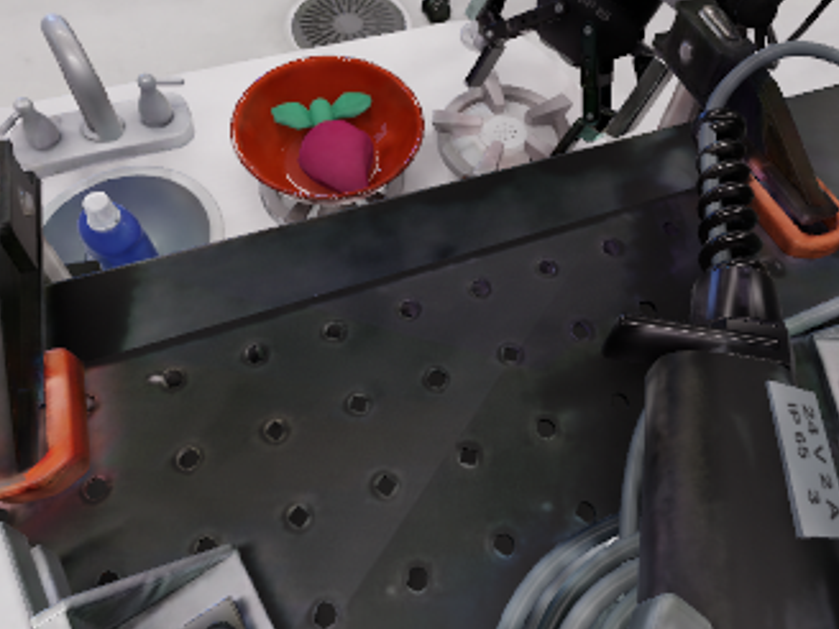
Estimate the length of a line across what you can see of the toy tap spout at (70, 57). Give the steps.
True size ≈ 10.1 cm
Opposite edges: (48, 13), (112, 140)
Size in the image = √((112 − 48)² + (140 − 13)²) = 142 px
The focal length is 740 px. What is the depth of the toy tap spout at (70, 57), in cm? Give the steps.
Depth = focal length × true size ÷ size in the image = 740 × 10.1 ÷ 142 = 52.6 cm
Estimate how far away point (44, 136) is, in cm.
64.1
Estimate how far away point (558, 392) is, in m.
0.228
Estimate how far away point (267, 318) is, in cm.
23.7
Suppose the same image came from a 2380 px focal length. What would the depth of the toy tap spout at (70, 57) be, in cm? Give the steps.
Depth = focal length × true size ÷ size in the image = 2380 × 10.1 ÷ 142 = 169.3 cm
